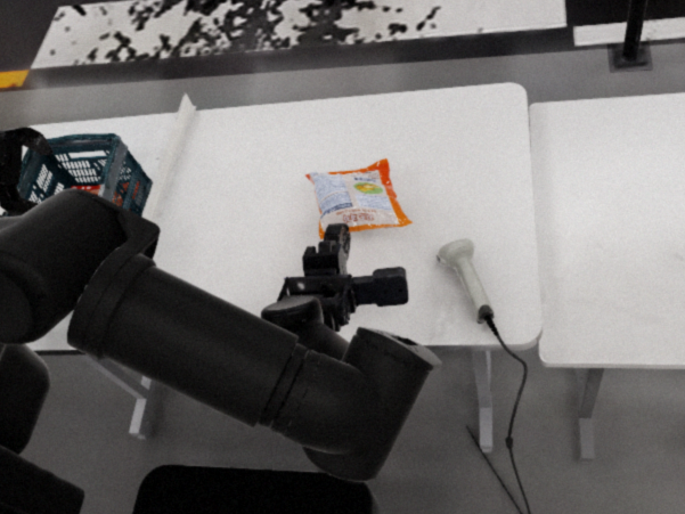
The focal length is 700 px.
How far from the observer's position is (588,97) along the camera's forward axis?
7.750ft

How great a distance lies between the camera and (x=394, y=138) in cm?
145.5

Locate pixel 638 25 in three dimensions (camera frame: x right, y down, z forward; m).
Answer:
(0.968, -0.756, 2.271)

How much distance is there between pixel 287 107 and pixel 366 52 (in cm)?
123.8

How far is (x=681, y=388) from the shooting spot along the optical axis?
5.929 ft

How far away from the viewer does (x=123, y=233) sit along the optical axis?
0.628m

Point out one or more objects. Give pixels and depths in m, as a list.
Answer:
- orange snack bag [366,188]: 1.244 m
- light grey scanner [454,255]: 1.191 m
- white divider [155,193]: 1.478 m

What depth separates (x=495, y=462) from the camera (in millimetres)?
1808

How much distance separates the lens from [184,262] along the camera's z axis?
4.604ft

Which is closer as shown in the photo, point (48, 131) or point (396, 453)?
point (48, 131)

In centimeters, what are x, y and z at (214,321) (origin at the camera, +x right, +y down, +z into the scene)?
(-10.1, 5.2, 55.5)

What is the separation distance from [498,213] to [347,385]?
2.668 ft

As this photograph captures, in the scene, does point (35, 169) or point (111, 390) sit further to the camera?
point (111, 390)

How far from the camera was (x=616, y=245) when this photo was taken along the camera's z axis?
1.268m

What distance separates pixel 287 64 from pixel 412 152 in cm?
148.4

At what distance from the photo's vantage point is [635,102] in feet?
4.678

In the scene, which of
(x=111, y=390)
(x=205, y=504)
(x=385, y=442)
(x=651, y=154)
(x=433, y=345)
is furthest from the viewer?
(x=111, y=390)

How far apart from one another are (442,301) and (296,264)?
29.3cm
